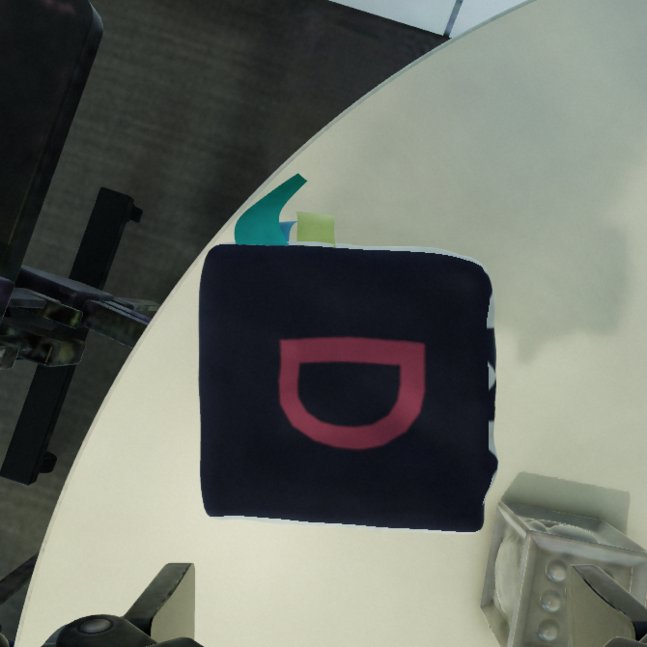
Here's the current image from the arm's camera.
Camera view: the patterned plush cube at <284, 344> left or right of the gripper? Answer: left
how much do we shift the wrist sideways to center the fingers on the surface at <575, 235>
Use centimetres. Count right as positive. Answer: +11.1
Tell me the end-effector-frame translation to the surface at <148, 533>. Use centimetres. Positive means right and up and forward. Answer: (-10.5, -3.3, +17.3)
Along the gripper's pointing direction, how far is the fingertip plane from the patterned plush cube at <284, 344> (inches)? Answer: 0.4
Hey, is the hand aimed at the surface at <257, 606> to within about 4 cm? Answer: No.
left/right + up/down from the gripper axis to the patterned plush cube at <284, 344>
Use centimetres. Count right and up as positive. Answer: (-2.4, +6.0)
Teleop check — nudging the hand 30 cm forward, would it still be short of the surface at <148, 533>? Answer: No.
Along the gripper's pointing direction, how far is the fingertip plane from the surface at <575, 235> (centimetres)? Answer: 17.3
